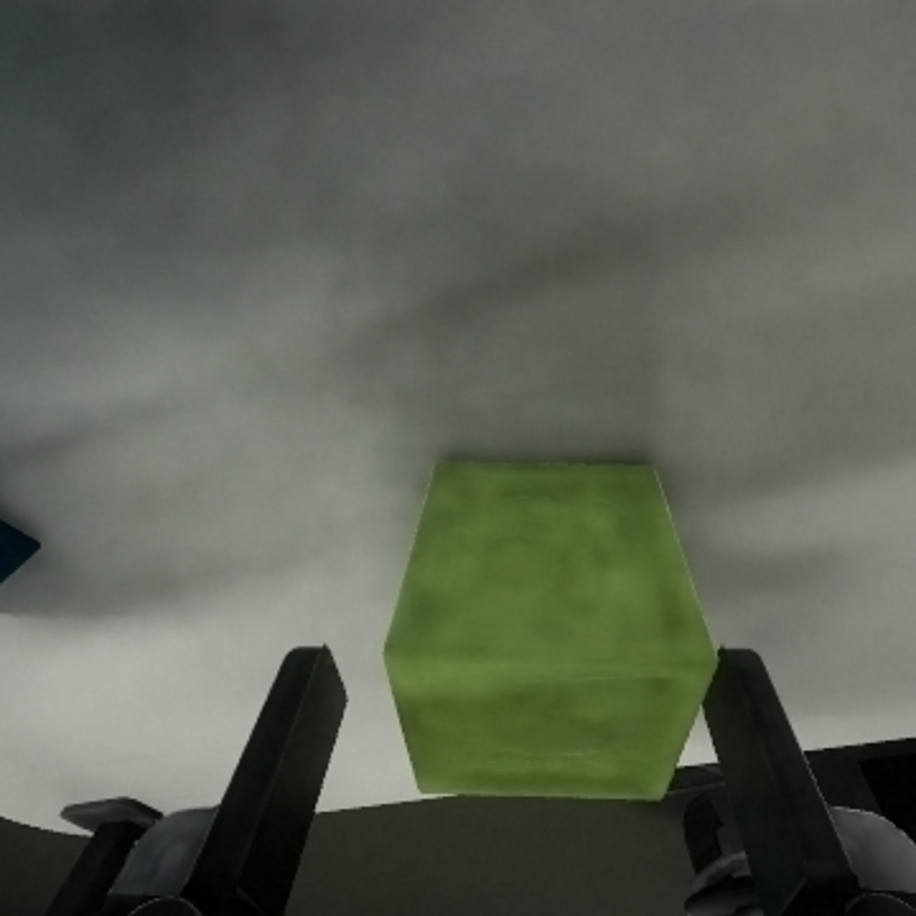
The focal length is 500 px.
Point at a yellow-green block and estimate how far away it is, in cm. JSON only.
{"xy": [563, 617], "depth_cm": 8.7}
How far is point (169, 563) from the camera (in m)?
0.147
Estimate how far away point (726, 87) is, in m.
0.079
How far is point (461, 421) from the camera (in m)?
0.117
